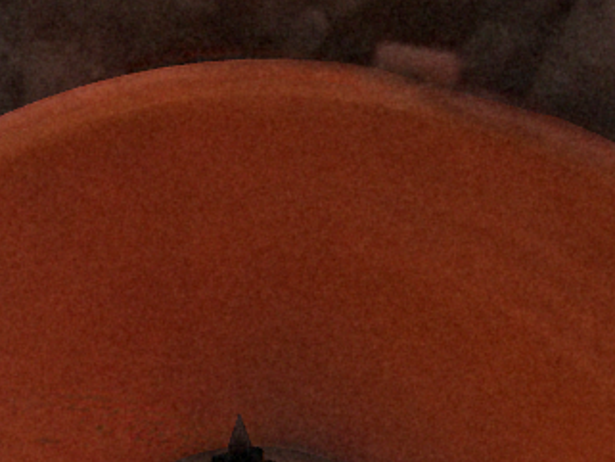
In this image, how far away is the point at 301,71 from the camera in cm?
19.3

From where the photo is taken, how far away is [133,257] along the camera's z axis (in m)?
0.221

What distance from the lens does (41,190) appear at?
0.627 feet

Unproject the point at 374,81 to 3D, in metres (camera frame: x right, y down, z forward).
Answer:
(0.016, -0.038, 0.192)

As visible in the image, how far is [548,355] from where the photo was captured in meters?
0.213

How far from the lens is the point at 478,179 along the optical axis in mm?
197

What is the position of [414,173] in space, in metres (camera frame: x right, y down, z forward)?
(0.028, -0.015, 0.203)

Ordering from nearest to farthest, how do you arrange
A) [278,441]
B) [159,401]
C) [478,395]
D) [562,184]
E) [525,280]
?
[562,184] → [525,280] → [478,395] → [159,401] → [278,441]

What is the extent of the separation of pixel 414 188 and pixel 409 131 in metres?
0.018

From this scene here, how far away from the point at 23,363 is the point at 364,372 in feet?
0.374

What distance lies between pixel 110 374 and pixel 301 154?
0.103 metres

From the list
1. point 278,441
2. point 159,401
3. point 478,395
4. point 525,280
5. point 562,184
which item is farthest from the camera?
point 278,441

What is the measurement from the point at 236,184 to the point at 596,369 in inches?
4.17

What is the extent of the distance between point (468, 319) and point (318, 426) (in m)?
0.089

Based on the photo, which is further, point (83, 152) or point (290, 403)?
point (290, 403)

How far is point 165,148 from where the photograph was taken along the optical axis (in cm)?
20.0

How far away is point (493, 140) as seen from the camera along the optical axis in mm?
189

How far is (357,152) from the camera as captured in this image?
0.204 metres

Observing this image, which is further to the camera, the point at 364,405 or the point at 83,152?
the point at 364,405

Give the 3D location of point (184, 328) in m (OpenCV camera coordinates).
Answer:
(-0.042, 0.033, 0.248)

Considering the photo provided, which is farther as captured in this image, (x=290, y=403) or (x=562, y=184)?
(x=290, y=403)

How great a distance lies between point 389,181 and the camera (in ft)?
0.679

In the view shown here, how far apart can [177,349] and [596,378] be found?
0.421ft
